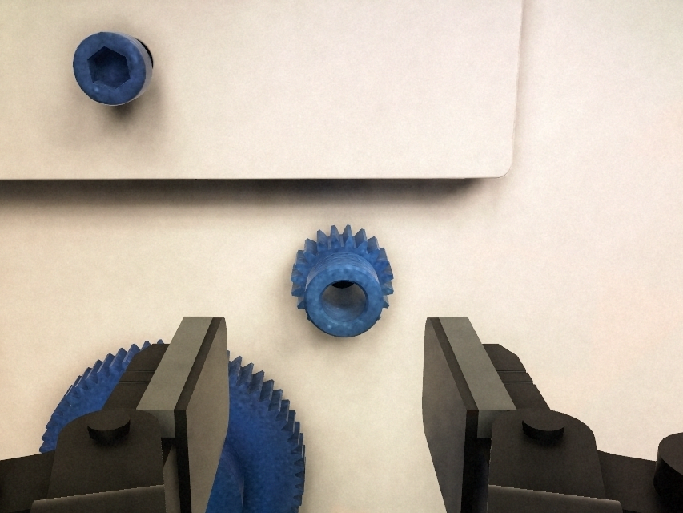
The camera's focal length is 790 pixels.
The depth at the small blue bolt near (124, 61) is 0.143 meters.
Point (496, 311) has a depth from the camera of 0.185 meters.
From the look of it, point (268, 498) is 0.187 meters from the camera.
The Euclidean distance from point (383, 171) to the small blue bolt near (124, 61) measures 0.054 meters.
Seen from the camera, point (383, 285) lies at a depth of 0.171 meters.
The depth of point (383, 171) is 0.160 meters.
Along the camera's viewing axis, point (505, 6) is 0.151 meters out.
Point (110, 366) is at a depth of 0.177 meters.
